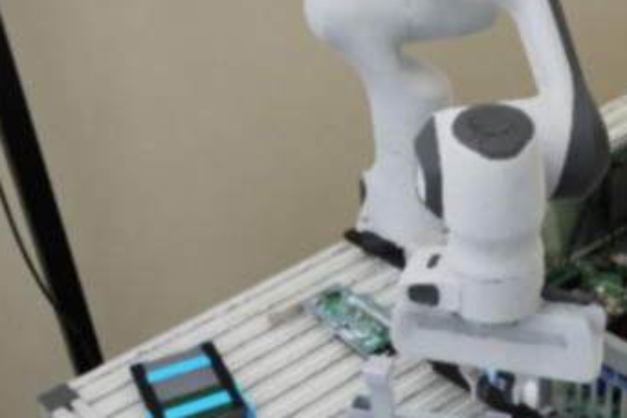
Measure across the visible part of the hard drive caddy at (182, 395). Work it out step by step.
True size ≈ 11.1 cm
Opposite edges: (145, 410), (232, 377)
Size in pixels = √((232 - 145)² + (410 - 377)²) = 93 px
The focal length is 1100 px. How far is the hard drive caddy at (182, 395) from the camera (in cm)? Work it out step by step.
Distance = focal length · true size / size in pixels = 1100 · 11.1 / 93 = 131.3 cm
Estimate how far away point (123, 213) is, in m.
2.256
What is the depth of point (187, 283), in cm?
244.3
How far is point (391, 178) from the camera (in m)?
1.520
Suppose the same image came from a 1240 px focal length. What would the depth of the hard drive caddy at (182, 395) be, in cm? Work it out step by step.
Distance = focal length · true size / size in pixels = 1240 · 11.1 / 93 = 148.0 cm
